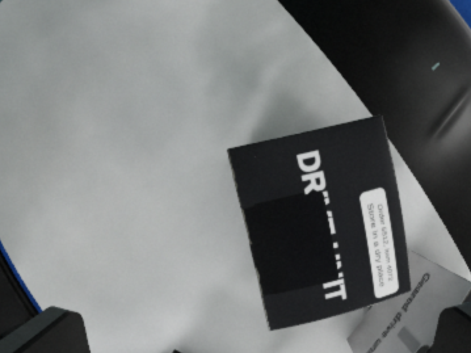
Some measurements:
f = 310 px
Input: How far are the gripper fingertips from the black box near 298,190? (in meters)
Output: The gap is 0.044 meters.
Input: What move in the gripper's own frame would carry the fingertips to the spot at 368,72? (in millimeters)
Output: You'd move 97 millimeters right, 119 millimeters up and 180 millimeters forward.
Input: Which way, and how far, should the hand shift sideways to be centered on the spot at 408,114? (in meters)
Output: That's 0.134 meters right.
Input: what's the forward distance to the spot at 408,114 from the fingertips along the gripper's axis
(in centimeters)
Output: About 17.8 centimeters along the axis.
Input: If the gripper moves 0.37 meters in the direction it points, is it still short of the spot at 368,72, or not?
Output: no
